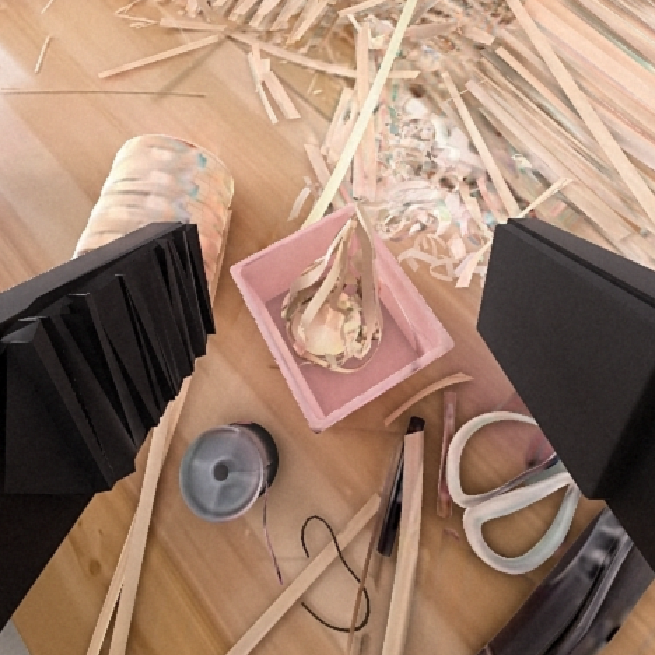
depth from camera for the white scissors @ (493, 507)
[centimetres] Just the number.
20.9
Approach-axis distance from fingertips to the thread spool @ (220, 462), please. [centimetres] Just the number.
5.6
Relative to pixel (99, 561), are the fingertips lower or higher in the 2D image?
higher
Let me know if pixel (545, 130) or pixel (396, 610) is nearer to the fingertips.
pixel (396, 610)
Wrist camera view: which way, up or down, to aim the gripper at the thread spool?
down
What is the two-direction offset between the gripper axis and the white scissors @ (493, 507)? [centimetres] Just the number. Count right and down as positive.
[9.0, 17.3]
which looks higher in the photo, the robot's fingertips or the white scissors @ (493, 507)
the robot's fingertips
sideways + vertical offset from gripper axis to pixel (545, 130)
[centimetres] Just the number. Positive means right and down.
[18.3, -2.9]
